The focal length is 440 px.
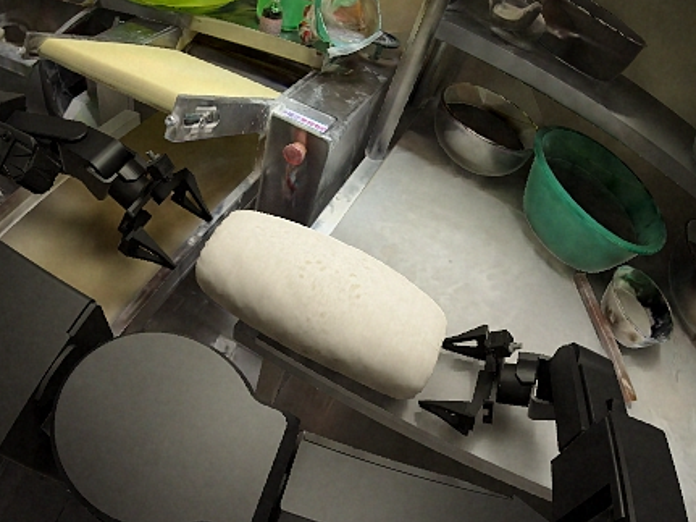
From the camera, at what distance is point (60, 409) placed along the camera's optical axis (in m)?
0.187

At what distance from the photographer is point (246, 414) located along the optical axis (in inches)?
8.74

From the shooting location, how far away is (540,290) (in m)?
0.782

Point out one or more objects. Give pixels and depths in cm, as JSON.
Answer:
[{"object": "dark deep pan", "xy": [583, 36], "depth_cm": 65.8}, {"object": "crumpled plastic bag", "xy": [348, 25], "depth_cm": 82.3}, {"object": "metal shelf rack", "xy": [467, 16], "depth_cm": 71.4}, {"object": "large white dough roll", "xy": [255, 257], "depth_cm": 51.9}]

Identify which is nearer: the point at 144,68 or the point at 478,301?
the point at 144,68

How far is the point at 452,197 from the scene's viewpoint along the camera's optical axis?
2.859 ft

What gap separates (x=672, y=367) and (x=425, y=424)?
0.641 meters

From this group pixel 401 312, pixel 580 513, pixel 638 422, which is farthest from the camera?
pixel 401 312

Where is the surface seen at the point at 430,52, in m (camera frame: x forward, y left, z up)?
(0.965, -0.201, 0.506)

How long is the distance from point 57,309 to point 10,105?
0.519 m

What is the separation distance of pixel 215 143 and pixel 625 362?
0.967 meters

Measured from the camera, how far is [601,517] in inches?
10.31

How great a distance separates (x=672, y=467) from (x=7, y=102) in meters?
0.934

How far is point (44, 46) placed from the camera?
51.1 centimetres

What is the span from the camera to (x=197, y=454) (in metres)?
0.199

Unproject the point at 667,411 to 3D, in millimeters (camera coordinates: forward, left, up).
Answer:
(685, -650, -310)

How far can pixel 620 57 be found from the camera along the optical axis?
0.668 m
